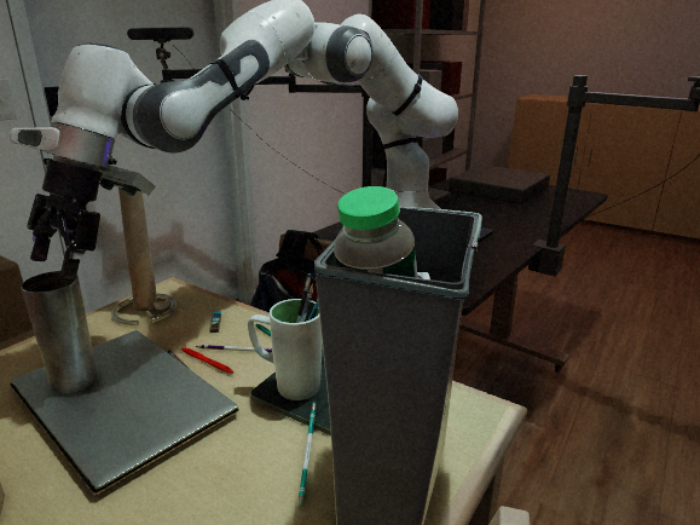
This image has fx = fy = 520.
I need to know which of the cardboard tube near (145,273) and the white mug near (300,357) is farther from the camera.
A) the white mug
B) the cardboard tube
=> B
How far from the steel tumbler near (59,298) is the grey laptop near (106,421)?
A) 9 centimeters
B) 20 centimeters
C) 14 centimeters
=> B
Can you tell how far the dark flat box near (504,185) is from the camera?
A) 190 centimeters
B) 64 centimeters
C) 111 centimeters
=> A
